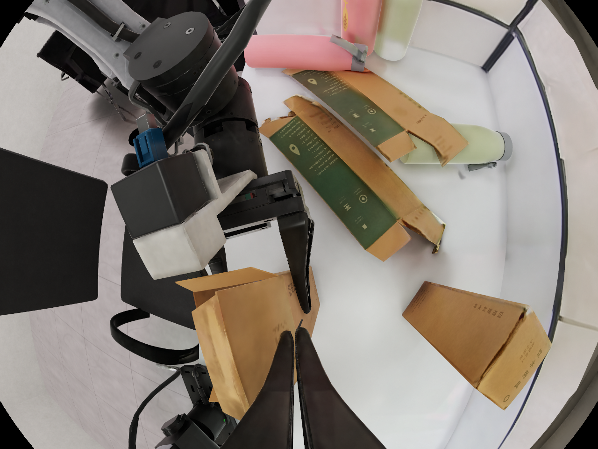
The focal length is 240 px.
**Question:** Which has more distance from the camera: the cardboard box located at <309, 145> or the standing brown box located at <508, 340>?
A) the standing brown box
B) the cardboard box
**Answer:** B) the cardboard box

**Question:** The spot at pixel <216, 358> and the cardboard box located at <309, 145>: distance?
A) 58.1 centimetres
B) 118.4 centimetres
C) 14.0 centimetres
D) 28.5 centimetres
**Answer:** D) 28.5 centimetres

**Question:** By what amount is the spot at pixel <373, 82> deeper than the spot at pixel <127, 208>?
A) 6.4 centimetres
B) 3.4 centimetres
C) 23.3 centimetres
D) 12.2 centimetres
**Answer:** C) 23.3 centimetres

**Question:** Let me know the depth of the spot at pixel <294, 234>.
A) 15.1 centimetres
B) 4.5 centimetres
C) 6.7 centimetres
D) 10.1 centimetres
**Answer:** A) 15.1 centimetres

**Question:** Tell me the distance between the camera and the spot at pixel <307, 38>.
A) 15.7 centimetres
B) 8.3 centimetres
C) 29.8 centimetres
**Answer:** C) 29.8 centimetres

**Question:** Range to the spot at pixel <484, 141>?
A) 25.7 centimetres
B) 13.4 centimetres
**Answer:** A) 25.7 centimetres

